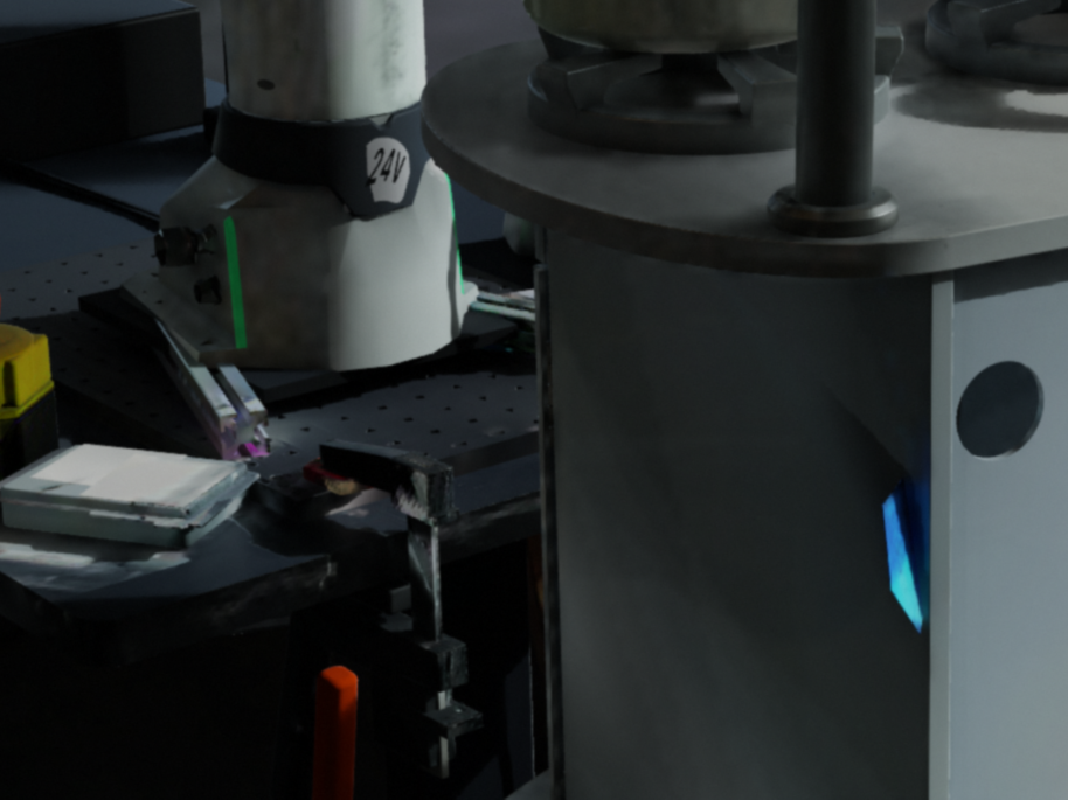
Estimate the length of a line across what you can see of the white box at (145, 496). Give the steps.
True span ≈ 12.7 cm
Edge pixels: (3, 479), (239, 508)
Span in the image = √((239 - 3)² + (508 - 479)²) = 238 px
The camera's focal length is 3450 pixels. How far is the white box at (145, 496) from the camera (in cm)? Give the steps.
Depth = focal length × true span / span in the image = 3450 × 12.7 / 238 = 184.1 cm
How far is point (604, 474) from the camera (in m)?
1.346
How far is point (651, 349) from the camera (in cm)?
129.0
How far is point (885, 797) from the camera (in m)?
1.187
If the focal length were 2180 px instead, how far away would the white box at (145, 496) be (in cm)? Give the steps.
Depth = focal length × true span / span in the image = 2180 × 12.7 / 238 = 116.3 cm
